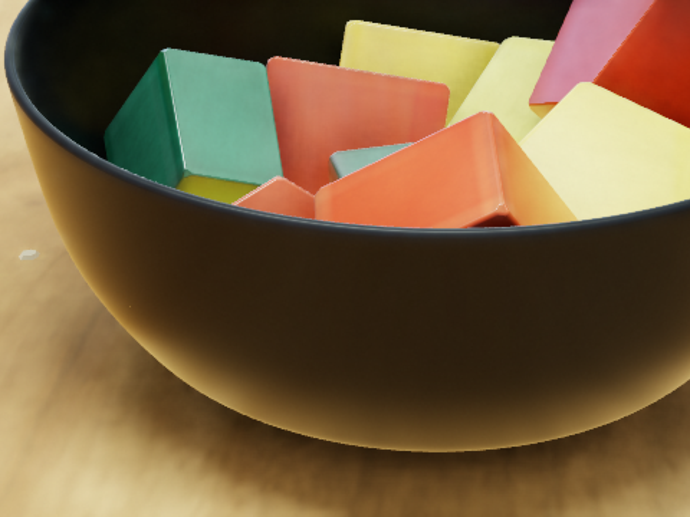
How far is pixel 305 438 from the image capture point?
430 millimetres

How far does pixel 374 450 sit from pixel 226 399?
32mm

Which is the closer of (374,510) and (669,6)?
(374,510)

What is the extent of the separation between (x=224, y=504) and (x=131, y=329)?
0.04 metres

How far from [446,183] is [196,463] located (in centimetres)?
8.3

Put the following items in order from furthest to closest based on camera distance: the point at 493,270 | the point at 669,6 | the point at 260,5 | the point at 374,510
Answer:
the point at 260,5, the point at 669,6, the point at 374,510, the point at 493,270

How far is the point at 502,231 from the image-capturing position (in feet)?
1.19

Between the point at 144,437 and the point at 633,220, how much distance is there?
116mm

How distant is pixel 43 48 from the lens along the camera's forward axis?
45.4 cm

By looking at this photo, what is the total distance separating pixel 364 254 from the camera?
1.204 ft

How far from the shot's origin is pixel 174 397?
1.454 feet

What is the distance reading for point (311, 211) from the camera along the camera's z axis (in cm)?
41.0

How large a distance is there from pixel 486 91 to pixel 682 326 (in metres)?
0.11

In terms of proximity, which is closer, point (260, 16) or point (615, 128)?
point (615, 128)

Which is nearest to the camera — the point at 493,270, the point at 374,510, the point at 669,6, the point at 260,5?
the point at 493,270

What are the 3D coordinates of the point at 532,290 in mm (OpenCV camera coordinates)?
(32, 6, 372)

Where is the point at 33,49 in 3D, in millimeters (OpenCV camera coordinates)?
(-64, -43, 447)

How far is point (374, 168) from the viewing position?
0.39 m

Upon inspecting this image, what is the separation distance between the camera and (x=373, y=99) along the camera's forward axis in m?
0.47

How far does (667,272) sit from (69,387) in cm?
13.3

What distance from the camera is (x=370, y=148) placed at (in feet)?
1.47

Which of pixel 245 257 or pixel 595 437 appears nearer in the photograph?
pixel 245 257

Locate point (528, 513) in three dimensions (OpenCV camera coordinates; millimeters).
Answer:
(34, 48, 408)
